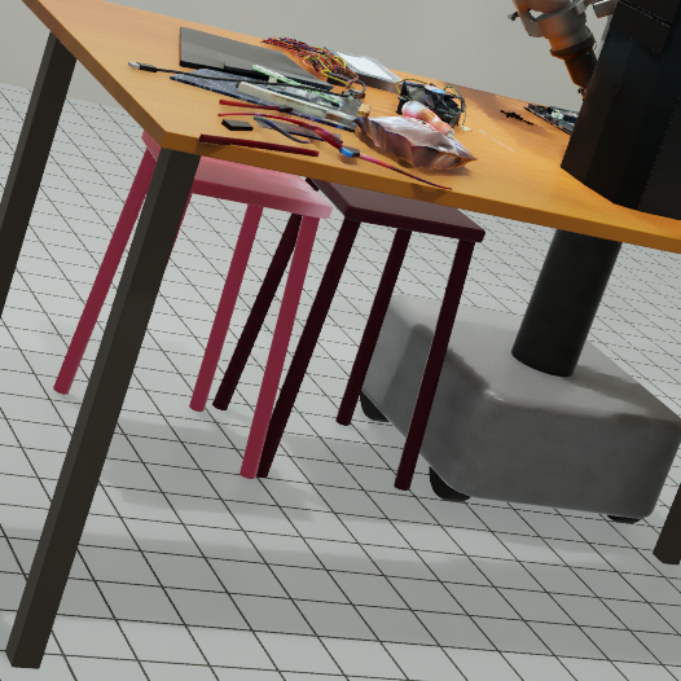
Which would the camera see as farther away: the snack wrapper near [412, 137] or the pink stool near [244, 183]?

The pink stool.

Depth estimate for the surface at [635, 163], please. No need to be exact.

Approx. 2.8 meters.

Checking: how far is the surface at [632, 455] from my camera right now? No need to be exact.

Approx. 3.8 meters.

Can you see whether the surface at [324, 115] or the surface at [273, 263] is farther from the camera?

The surface at [273, 263].

